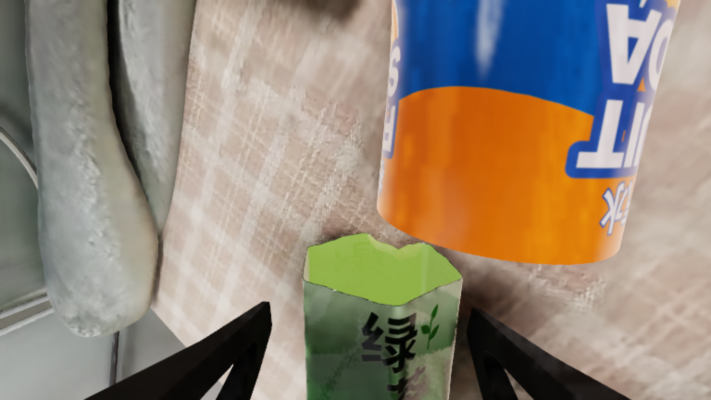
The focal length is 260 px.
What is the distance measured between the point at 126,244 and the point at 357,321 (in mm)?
179

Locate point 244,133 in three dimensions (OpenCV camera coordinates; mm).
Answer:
(-63, -38, 151)

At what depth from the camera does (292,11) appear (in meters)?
0.12

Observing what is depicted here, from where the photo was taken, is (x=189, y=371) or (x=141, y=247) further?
(x=141, y=247)

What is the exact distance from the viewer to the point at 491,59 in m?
0.05

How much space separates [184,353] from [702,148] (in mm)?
167

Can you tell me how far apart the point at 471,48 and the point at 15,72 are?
8.64 inches

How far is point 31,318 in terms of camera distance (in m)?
0.21

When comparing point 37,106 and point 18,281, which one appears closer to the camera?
point 37,106

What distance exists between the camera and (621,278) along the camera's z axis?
100 millimetres

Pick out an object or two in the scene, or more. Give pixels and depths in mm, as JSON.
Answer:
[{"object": "green tea bottle", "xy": [370, 329], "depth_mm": 79}, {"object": "white cable", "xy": [18, 153], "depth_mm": 149}]

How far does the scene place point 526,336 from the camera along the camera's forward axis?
4.57 inches

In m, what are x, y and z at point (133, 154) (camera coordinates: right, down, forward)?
(-0.134, -0.028, 0.159)

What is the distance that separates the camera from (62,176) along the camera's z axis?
14.0cm

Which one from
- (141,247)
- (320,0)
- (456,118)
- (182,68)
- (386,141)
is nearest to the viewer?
(456,118)

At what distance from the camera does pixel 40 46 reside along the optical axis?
0.393 ft

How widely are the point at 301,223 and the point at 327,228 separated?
0.054ft

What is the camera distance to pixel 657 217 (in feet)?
0.30
